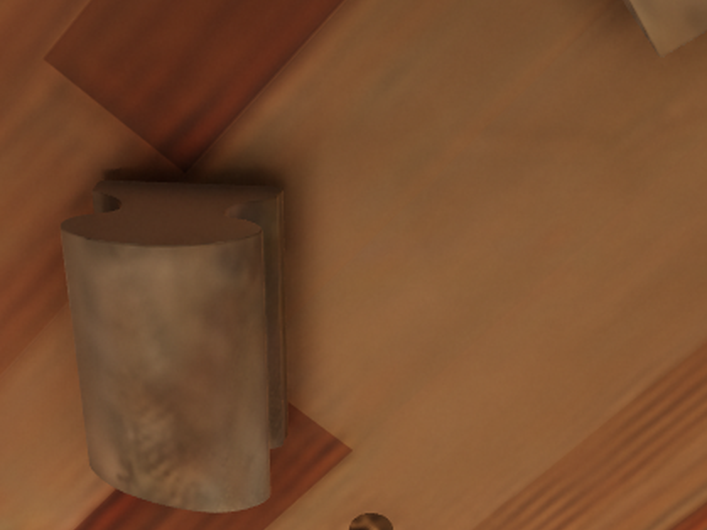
[INFO] depth reading for the spot at pixel (512, 411): 213 mm
[INFO] depth of the spot at pixel (205, 149): 193 mm
[INFO] Distance (the spot at pixel (205, 149), the spot at pixel (613, 134)): 70 mm
